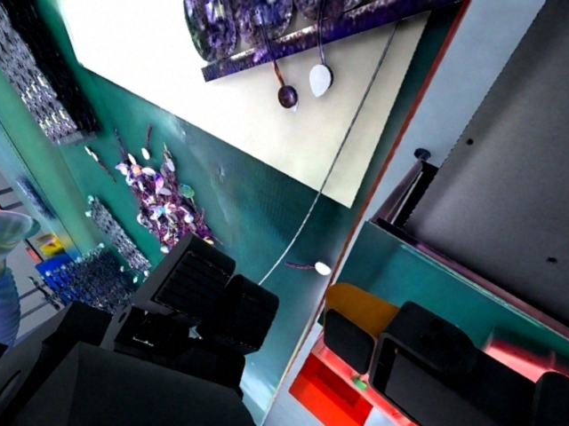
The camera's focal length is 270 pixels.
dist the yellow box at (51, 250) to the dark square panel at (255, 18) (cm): 113
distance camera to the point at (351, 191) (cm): 10
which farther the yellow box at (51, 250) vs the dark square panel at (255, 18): yellow box
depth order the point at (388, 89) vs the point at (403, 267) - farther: point at (403, 267)
